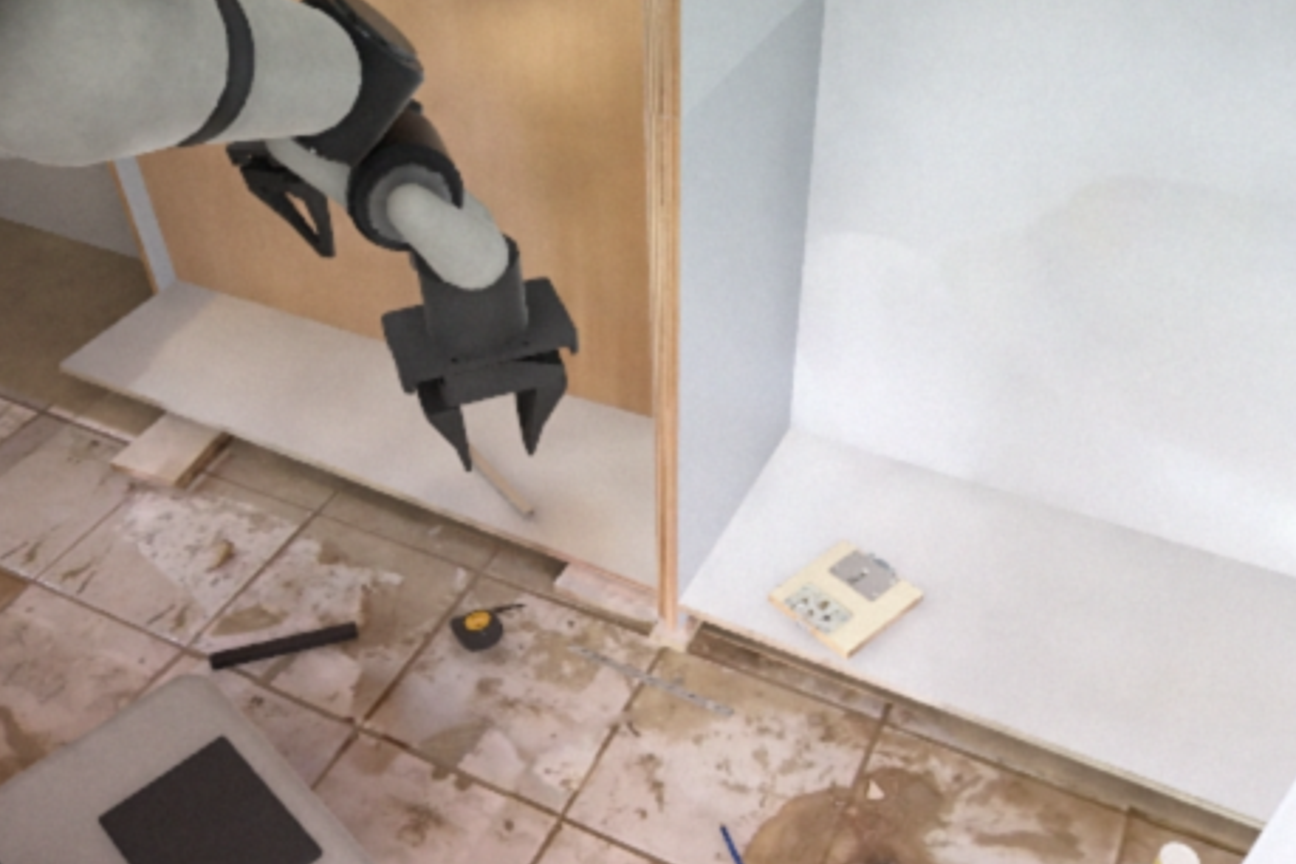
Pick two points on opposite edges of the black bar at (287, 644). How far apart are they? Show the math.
Physical size ≈ 20.2 cm
Endpoints: (209, 662), (357, 629)
Size in the image = √((357 − 209)² + (662 − 629)²) = 152 px
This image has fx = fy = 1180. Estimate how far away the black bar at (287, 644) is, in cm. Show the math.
Distance = focal length × physical size ÷ size in the image = 1180 × 20.2 ÷ 152 = 156.8 cm
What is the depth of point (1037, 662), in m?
1.465
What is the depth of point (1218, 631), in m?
1.486
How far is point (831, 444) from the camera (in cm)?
178.2
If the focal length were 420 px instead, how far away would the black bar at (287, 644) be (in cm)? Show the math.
Distance = focal length × physical size ÷ size in the image = 420 × 20.2 ÷ 152 = 55.8 cm
